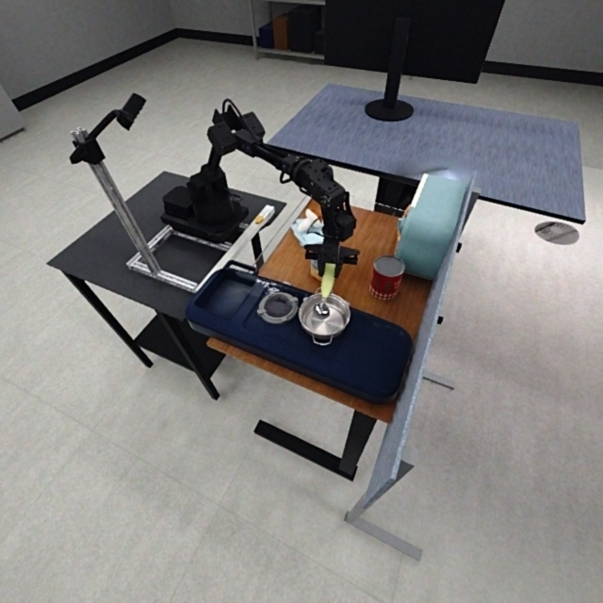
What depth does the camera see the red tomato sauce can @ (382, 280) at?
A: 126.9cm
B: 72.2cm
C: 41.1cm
B
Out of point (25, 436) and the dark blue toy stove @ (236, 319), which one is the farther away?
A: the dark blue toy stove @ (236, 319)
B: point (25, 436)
B
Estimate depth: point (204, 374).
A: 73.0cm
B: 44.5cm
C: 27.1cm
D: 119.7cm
D
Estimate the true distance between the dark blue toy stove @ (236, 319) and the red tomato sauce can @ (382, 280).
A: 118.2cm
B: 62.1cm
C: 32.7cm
C
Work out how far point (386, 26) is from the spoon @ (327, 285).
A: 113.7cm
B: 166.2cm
A
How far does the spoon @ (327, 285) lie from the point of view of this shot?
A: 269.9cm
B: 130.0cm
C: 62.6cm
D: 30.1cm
C
